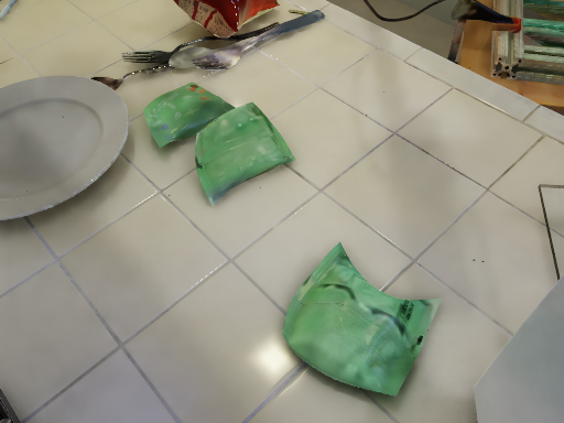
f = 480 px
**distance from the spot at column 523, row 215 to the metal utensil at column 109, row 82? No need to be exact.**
48 cm.

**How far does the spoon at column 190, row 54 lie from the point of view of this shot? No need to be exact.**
60 cm.

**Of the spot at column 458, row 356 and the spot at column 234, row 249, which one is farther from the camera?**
The spot at column 234, row 249.

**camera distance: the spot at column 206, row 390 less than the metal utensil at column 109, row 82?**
Yes.

